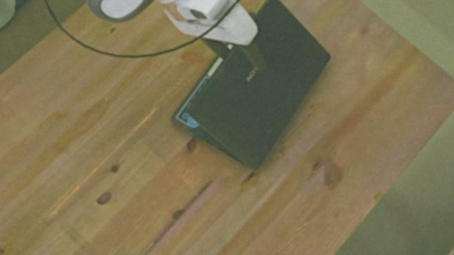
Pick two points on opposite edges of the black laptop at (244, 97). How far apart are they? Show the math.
Physical size ≈ 30.6 cm
Endpoints: (212, 146), (297, 19)
Apparent size = sqrt((297 - 212)^2 + (146 - 19)^2) = 153 px
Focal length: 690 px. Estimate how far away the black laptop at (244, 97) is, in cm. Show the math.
Depth = focal length * physical size / apparent size = 690 * 30.6 / 153 = 138.0 cm
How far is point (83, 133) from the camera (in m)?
1.376
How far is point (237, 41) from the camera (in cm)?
119.8
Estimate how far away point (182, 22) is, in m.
1.274
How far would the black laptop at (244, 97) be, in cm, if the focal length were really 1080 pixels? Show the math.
Depth = focal length * physical size / apparent size = 1080 * 30.6 / 153 = 216.0 cm
